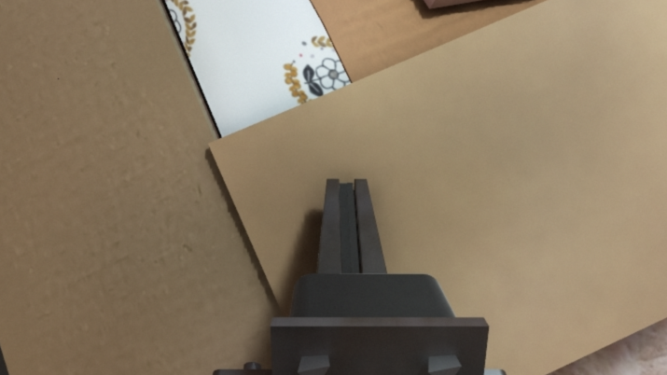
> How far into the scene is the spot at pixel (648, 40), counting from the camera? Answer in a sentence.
The camera sees the spot at pixel (648, 40) at a depth of 0.170 metres.
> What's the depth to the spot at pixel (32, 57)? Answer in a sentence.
The distance from the camera to the spot at pixel (32, 57) is 0.184 metres.
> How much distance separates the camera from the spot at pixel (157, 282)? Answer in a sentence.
From the lens, the spot at pixel (157, 282) is about 0.166 metres away.
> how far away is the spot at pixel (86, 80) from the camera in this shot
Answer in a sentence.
The spot at pixel (86, 80) sits 0.178 metres from the camera.
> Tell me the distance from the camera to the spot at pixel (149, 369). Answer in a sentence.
The depth of the spot at pixel (149, 369) is 0.164 metres.
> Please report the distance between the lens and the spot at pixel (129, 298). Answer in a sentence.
The distance between the camera and the spot at pixel (129, 298) comes out to 0.168 metres.
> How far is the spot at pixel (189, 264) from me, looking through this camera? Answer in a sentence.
The camera is separated from the spot at pixel (189, 264) by 0.164 metres.
